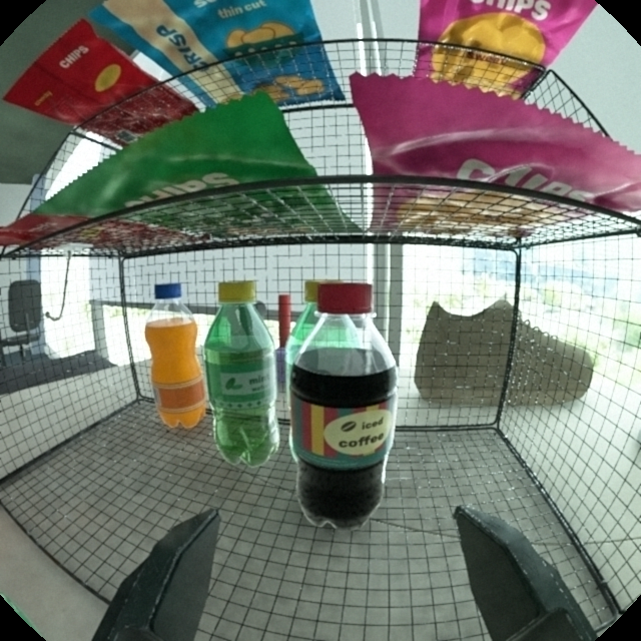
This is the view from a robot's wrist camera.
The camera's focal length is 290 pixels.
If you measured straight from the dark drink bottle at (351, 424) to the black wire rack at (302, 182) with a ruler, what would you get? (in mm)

about 113 millimeters

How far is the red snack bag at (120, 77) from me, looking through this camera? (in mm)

about 149 millimeters

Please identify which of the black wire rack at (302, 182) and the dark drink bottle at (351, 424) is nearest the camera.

the black wire rack

